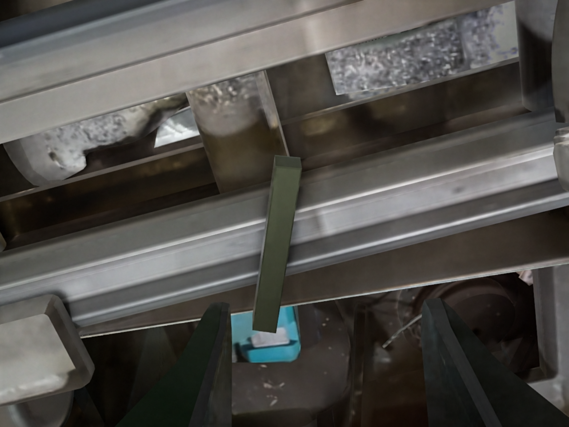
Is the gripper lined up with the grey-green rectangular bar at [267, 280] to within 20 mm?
no
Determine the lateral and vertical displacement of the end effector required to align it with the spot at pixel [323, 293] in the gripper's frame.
To line the gripper up with the spot at pixel [323, 293] in its own frame, it should move 17 mm right and 136 mm down.
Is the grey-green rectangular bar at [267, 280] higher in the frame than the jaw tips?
Yes.
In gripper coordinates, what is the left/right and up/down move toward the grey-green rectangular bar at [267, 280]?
The sideways and vertical offset from the gripper's axis to the grey-green rectangular bar at [267, 280] is 19 mm left and 47 mm down.
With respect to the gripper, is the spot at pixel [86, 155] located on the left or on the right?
With respect to the fingers, the spot at pixel [86, 155] is located on the left.
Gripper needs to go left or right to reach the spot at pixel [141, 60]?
With the gripper as reference, the spot at pixel [141, 60] sits to the left.
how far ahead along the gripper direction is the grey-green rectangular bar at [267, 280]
The forward offset of the grey-green rectangular bar at [267, 280] from the gripper's fingertips along the tool axis is 126 mm.
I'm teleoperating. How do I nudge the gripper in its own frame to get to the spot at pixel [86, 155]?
Using the gripper's own axes, the move from the fingertips to the spot at pixel [86, 155] is 163 mm left, 44 mm down and 325 mm forward.
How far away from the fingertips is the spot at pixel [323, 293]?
The gap between the jaw tips and the spot at pixel [323, 293] is about 307 mm.
